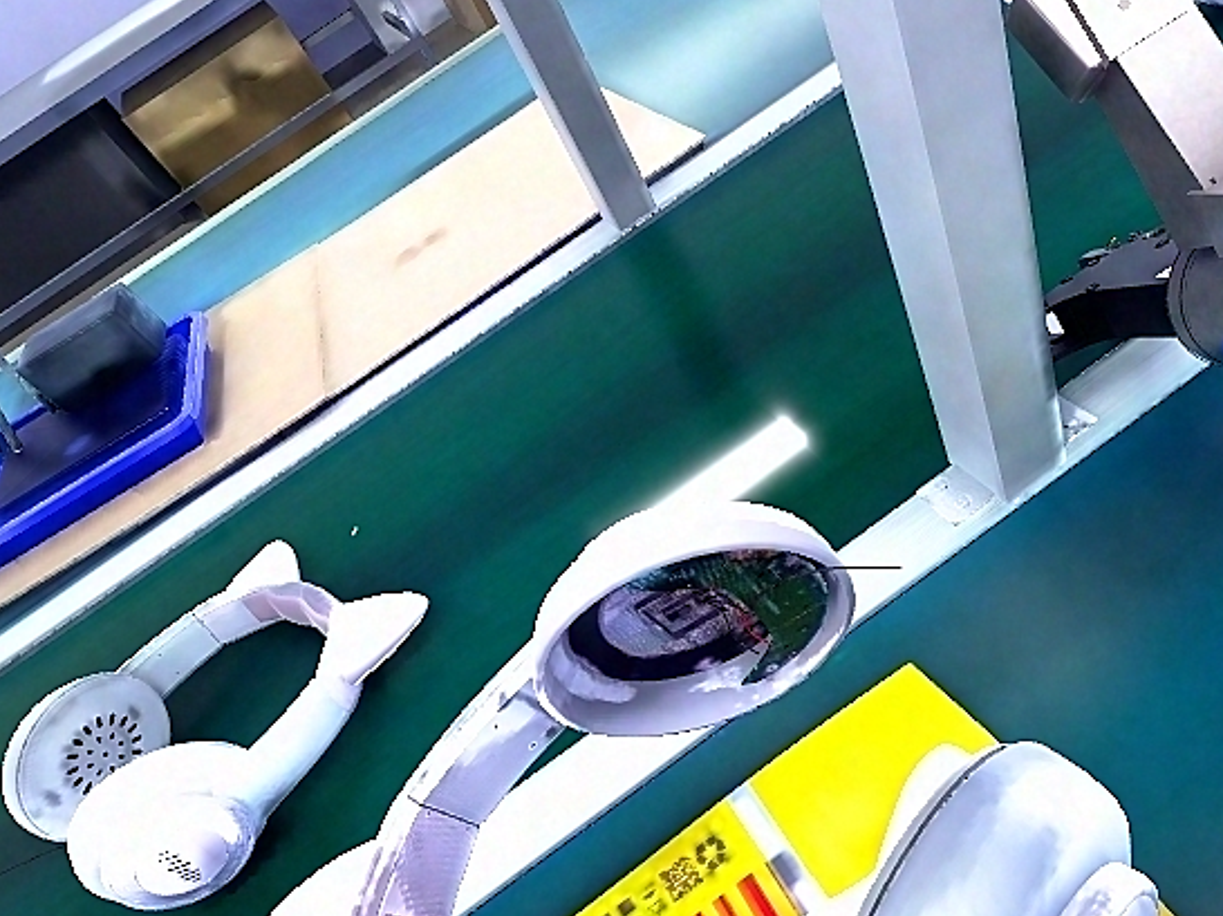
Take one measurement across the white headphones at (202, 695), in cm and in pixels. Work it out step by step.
Real size ≈ 21.6 cm
Edge pixels: (76, 872), (297, 564)
Apparent size = √((297 − 76)² + (872 − 564)²) = 379 px
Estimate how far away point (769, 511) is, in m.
0.240
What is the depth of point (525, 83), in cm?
106.9
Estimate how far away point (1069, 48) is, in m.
0.316
